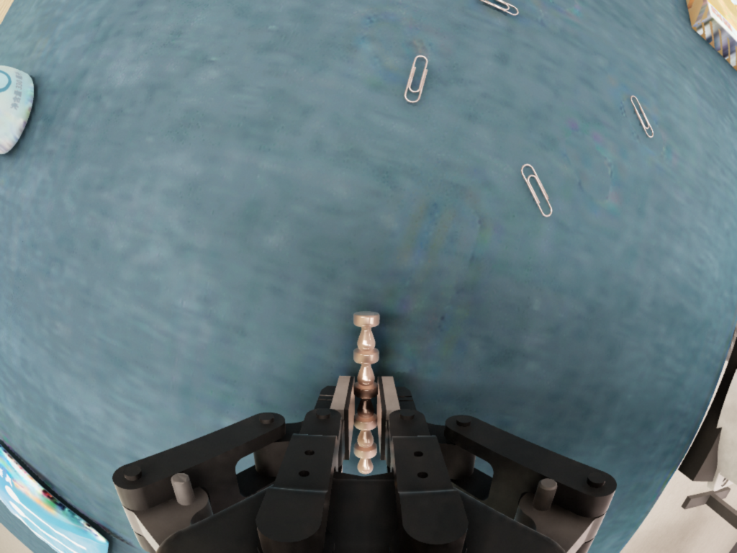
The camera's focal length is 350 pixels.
Point (254, 371) is at a depth of 6.4 inches.
Of point (340, 270) and point (343, 484), the more remote from the camera is point (340, 270).
Of point (25, 467) and the beaded rod @ (368, 388), nearest the camera position is the beaded rod @ (368, 388).
The 3D distance between the beaded rod @ (368, 388) and point (490, 286) comes to 2.9 inches.
The distance from the camera to point (490, 286) comes out to 6.2 inches.
